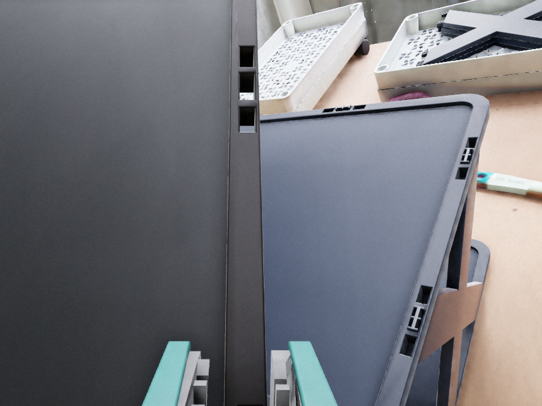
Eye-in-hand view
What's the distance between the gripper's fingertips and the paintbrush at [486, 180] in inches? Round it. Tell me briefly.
Looks like 17 in.
